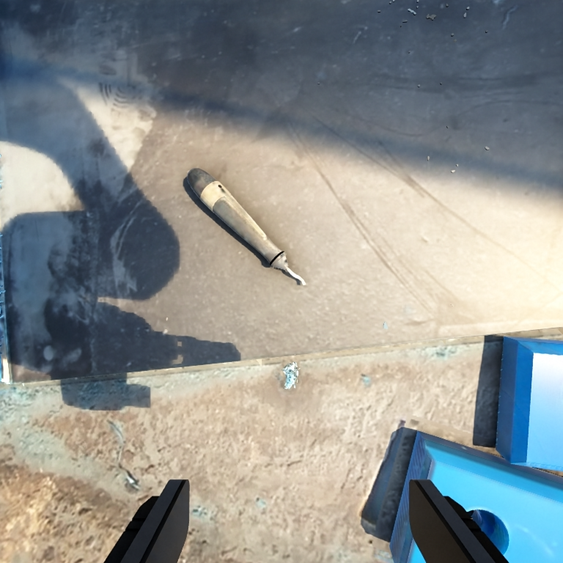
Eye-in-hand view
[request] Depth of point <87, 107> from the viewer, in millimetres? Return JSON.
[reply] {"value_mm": 315}
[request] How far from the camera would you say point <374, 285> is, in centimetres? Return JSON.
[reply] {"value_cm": 26.7}
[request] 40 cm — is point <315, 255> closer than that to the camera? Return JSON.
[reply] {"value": true}
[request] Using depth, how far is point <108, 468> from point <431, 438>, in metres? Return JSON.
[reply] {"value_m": 0.357}
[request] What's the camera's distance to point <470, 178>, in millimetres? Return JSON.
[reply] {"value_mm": 254}
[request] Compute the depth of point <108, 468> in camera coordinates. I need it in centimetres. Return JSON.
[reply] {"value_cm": 33.6}
